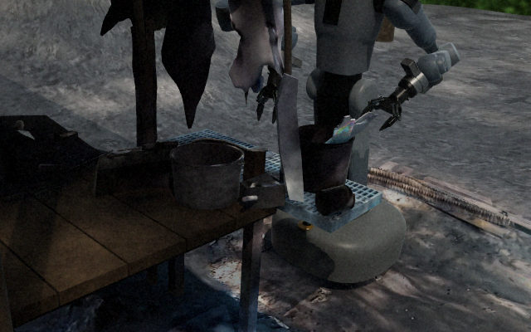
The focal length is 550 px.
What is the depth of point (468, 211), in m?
2.989
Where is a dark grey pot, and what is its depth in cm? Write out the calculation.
Pixel: (211, 181)
Edges: (172, 175), (240, 175)
Size in pixels = 240 - 172 = 68 px
Real size ≈ 20.1 cm
Distance from the camera = focal length * real size / size in pixels = 550 * 20.1 / 68 = 162.6 cm
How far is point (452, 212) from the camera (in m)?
3.031
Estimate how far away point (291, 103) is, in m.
1.510
